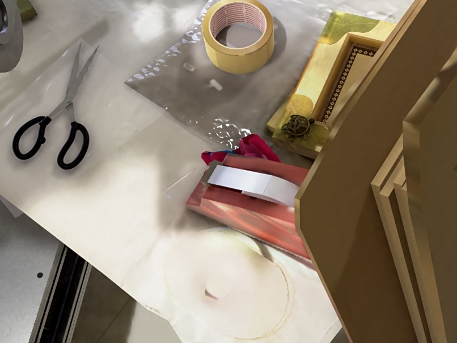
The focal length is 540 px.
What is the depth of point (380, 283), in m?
0.60
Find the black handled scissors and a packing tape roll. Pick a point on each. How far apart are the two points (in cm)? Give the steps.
Black handled scissors: at (75, 87), depth: about 76.2 cm
Packing tape roll: at (231, 12), depth: about 76.1 cm
Gap in the image plane: about 24.3 cm
Depth gap = 76.2 - 76.1 = 0.1 cm
Distance = sqrt(gap in the image plane^2 + depth gap^2) = sqrt(24.3^2 + 0.1^2) = 24.3 cm
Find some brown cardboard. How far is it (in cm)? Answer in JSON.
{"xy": [366, 139], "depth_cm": 46.0}
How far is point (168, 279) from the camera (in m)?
0.64
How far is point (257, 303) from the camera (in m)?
0.63
